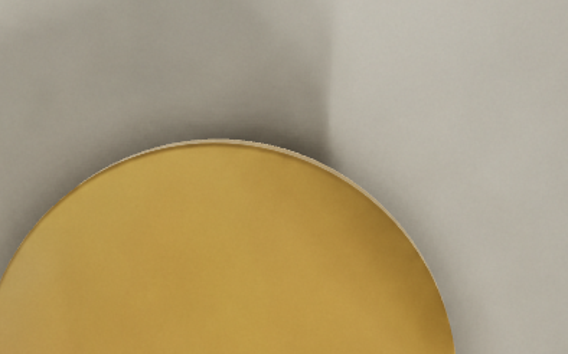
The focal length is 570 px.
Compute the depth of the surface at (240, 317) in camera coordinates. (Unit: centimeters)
Depth: 8.4 cm.

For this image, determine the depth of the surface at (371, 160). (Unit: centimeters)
Roughly 10.2 cm.

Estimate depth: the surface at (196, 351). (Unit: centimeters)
8.4 cm, roughly.

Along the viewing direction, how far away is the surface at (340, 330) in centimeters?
The surface at (340, 330) sits about 8.4 cm away.

